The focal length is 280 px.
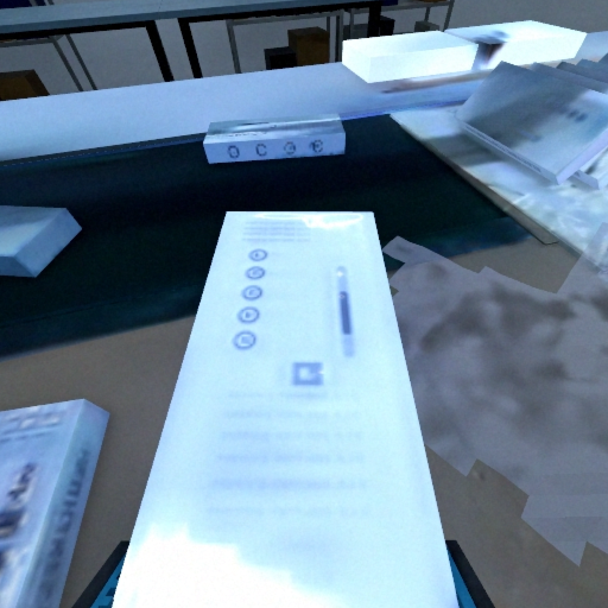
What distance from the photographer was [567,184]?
0.376 metres

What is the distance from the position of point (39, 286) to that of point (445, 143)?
0.591 metres

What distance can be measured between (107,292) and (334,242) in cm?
26.6

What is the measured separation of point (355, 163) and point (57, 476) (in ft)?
1.614

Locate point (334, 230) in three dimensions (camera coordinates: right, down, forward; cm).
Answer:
(1.7, -4.0, 16.4)

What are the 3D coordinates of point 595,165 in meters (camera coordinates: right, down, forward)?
(0.354, -0.165, 0.351)

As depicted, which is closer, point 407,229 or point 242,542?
point 242,542

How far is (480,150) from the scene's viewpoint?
455mm

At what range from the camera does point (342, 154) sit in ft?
1.586

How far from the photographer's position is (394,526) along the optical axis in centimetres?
7.5

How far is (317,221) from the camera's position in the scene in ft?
0.556

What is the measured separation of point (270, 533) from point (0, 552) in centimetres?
16.7

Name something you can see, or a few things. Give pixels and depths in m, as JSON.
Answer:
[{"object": "shallow pale carton", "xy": [553, 211], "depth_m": 0.339}]

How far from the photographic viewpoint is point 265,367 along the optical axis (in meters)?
0.109

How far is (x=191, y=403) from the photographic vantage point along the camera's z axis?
100mm

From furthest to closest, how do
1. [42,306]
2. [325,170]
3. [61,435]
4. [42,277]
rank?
[325,170]
[42,277]
[42,306]
[61,435]

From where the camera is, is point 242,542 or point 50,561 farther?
point 50,561

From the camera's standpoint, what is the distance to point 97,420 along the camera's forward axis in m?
0.197
